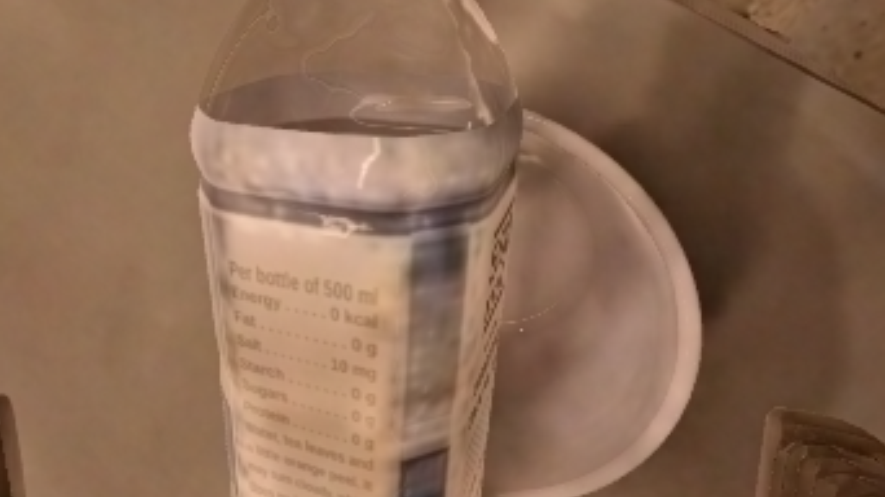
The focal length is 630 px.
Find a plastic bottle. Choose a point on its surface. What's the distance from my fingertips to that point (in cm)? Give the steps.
Where the fingertips would meet: pixel (385, 441), depth ≈ 11.4 cm
Plastic bottle: pixel (309, 267), depth ≈ 11.2 cm
Forward = object depth − fingertip depth = 11.2 − 11.4 = -0.2 cm
Right of the fingertips ≈ -1.4 cm
Down from the fingertips ≈ -3.1 cm
Straight-line distance = √(forward² + right² + down²) = √((-0.2)² + (-1.4)² + (-3.1)²) = 3.4 cm
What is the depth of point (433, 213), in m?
0.11
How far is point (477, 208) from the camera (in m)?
0.11
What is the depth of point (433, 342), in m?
0.12
